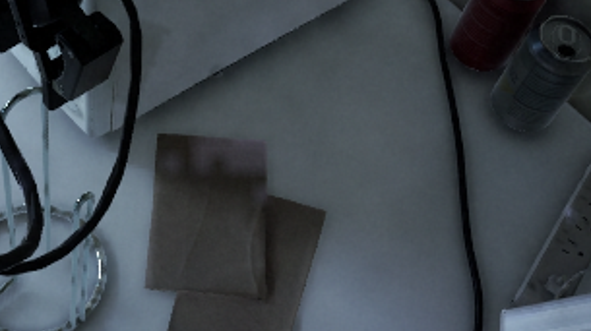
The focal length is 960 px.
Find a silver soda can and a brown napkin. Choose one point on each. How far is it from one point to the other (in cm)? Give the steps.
Silver soda can: at (566, 59), depth ~ 88.9 cm
Brown napkin: at (216, 225), depth ~ 89.1 cm
Difference across the image ~ 36.0 cm
Depth difference = 89.1 - 88.9 = 0.2 cm
Total distance = sqrt(difference across the image**2 + depth difference**2) = sqrt(36.0**2 + 0.2**2) = 36.0 cm
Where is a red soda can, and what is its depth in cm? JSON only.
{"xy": [481, 33], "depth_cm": 97.9}
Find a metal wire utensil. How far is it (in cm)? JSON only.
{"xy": [74, 324], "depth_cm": 81.5}
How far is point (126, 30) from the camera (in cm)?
80.3
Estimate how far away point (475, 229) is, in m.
0.918
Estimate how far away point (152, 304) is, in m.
0.846
